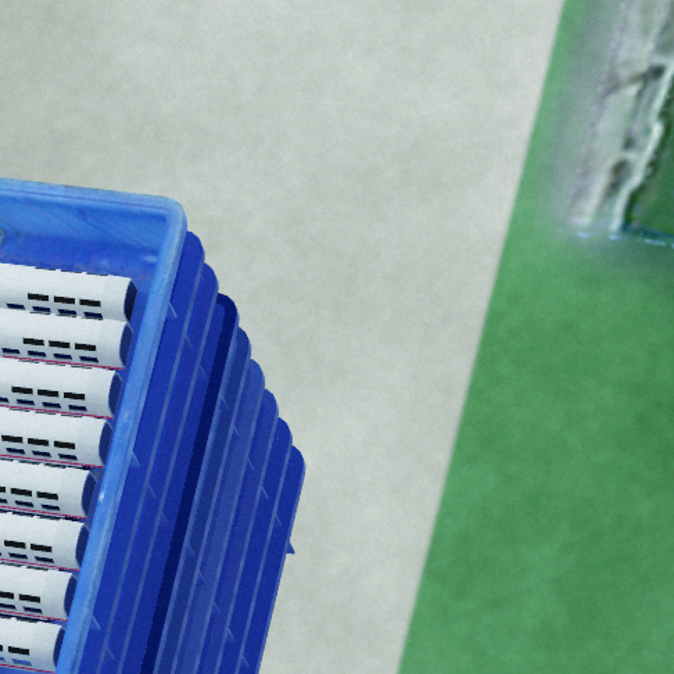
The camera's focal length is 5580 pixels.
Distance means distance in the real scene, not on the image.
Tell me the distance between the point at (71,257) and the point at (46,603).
1.0 ft.
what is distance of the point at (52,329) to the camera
14.7 ft.
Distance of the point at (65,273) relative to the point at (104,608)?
0.9 ft.
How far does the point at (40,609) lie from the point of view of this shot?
14.5 ft.
